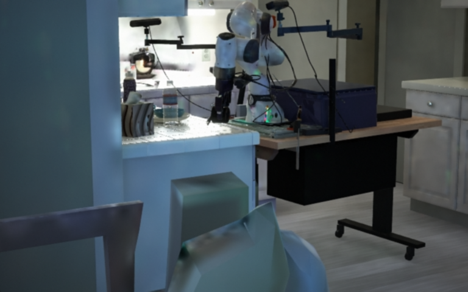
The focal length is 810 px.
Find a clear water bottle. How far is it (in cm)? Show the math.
Location: (172, 102)
Edge pixels: (170, 83), (170, 127)
Size in pixels = 127 - 83 = 44 px
Actual size ≈ 18.5 cm
Depth = focal length · actual size / size in pixels = 810 · 18.5 / 44 = 340.6 cm
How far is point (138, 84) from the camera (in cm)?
529.2
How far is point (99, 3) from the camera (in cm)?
284.1
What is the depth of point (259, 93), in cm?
401.3
